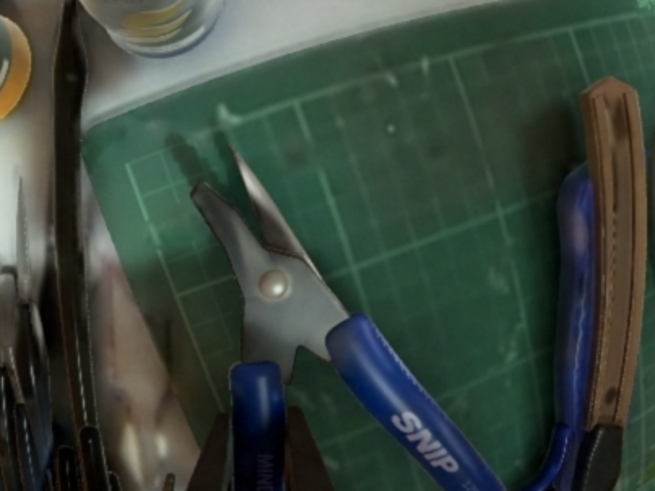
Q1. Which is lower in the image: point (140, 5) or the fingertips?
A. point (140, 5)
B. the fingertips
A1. B.

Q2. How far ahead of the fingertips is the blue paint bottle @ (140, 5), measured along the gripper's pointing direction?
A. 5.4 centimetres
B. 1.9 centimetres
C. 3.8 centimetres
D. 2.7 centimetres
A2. C.

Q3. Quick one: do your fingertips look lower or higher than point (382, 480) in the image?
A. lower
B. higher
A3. B.

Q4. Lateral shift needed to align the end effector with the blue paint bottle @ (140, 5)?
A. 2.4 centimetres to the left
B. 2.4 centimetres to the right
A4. A.

